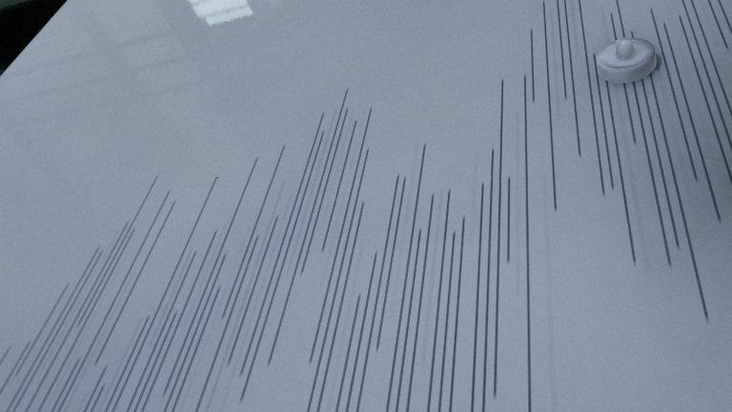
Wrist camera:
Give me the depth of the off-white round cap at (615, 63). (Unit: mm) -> 357 mm.
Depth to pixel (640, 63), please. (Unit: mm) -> 349 mm.
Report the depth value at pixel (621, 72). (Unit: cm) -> 35.2 cm.
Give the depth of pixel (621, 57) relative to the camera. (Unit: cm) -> 35.7 cm.
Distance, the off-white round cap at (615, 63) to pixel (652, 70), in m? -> 0.019 m.
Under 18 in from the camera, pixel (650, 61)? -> Yes.
